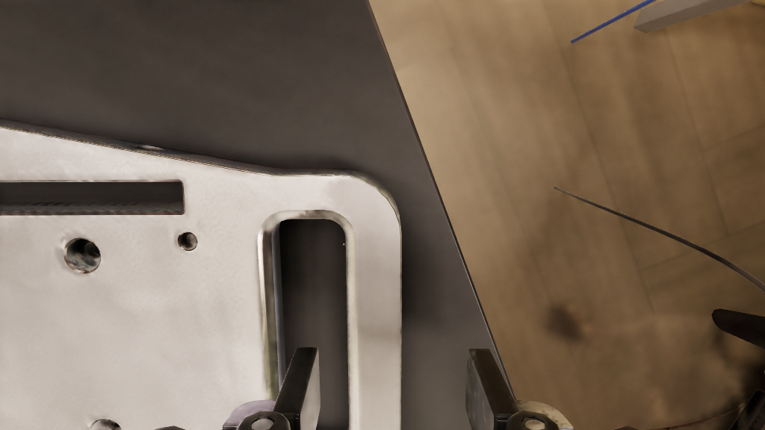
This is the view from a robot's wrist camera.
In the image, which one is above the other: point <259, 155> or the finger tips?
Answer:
point <259, 155>
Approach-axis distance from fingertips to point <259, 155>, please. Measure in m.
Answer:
about 0.040 meters
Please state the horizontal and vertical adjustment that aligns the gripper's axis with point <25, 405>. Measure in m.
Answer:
left 0.137 meters, then down 0.025 meters
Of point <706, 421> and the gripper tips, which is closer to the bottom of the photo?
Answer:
point <706, 421>
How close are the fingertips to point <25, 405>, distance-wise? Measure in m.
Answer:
about 0.141 meters
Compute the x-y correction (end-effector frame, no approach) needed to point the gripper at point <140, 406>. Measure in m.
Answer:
left 0.094 meters, then down 0.025 meters
